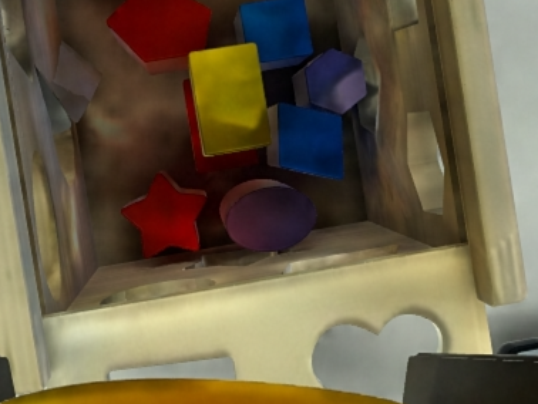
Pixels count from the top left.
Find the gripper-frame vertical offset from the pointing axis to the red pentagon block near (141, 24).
0.005 meters up
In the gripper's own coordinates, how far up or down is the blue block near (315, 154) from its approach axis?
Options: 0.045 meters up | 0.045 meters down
0.045 meters down
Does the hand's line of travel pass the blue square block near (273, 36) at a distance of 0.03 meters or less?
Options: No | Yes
Yes
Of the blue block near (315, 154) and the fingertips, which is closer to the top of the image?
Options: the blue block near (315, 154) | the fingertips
the blue block near (315, 154)
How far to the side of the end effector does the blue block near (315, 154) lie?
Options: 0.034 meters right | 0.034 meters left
0.034 meters right
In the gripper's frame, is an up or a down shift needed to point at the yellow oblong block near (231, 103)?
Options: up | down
down
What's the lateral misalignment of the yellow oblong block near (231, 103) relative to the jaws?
0.002 meters right
